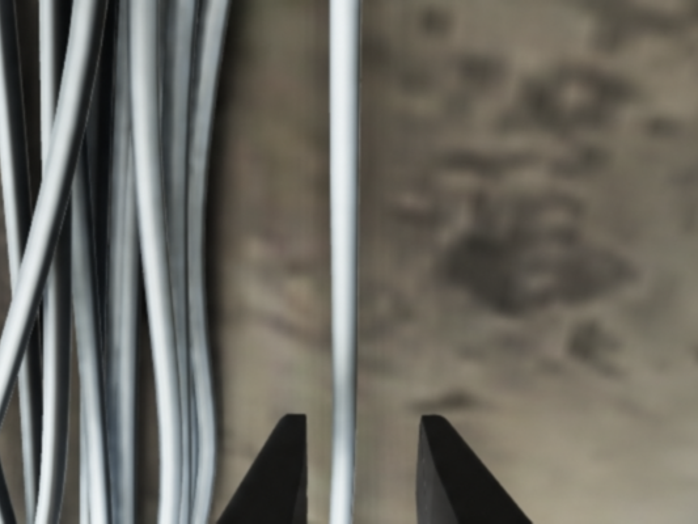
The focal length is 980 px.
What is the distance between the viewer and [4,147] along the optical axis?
12.3 cm

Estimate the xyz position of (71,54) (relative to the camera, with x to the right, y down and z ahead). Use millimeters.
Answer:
(-29, -22, 102)

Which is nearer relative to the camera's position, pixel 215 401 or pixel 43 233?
pixel 43 233

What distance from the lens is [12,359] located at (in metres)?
0.123

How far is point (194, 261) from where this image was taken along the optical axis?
0.130 metres

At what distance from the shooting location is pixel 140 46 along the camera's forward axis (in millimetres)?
106

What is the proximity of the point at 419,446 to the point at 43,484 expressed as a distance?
0.054 metres

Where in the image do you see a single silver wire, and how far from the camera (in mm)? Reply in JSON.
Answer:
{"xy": [341, 438], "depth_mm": 136}

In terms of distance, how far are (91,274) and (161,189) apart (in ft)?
0.060

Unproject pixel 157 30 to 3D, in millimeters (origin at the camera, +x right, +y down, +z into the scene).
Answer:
(-21, -25, 107)

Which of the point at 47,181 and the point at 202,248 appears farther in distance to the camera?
the point at 202,248

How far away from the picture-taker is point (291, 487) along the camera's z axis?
0.104 meters

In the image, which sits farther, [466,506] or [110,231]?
[110,231]

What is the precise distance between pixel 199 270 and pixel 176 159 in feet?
0.061

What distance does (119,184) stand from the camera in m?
0.125

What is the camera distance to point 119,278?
0.435ft

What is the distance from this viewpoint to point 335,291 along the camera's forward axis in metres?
0.123

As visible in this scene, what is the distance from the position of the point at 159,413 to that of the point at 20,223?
1.28 inches
